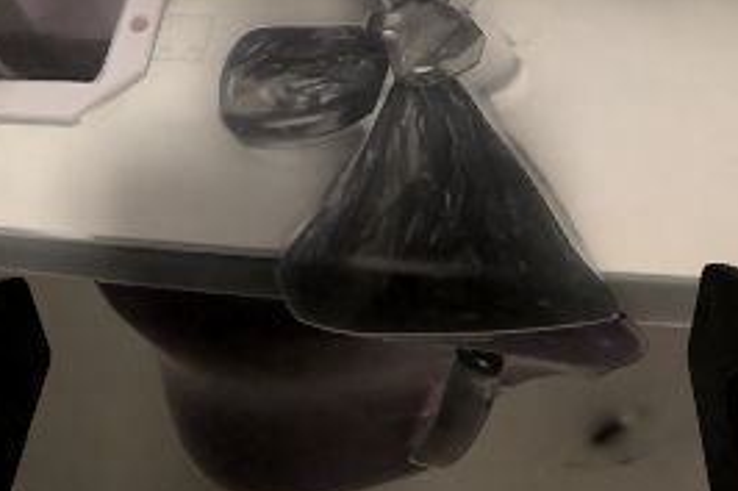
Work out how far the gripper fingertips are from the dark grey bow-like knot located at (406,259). roughly 132 millimeters
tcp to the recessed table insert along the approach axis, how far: roughly 207 millimeters
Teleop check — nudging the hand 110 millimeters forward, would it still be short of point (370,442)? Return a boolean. true
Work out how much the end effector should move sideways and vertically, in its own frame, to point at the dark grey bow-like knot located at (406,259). left by 3 millimeters / down by 59 millimeters
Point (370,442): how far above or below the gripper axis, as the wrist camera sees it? down by 253 millimeters
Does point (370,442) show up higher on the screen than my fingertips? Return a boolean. false
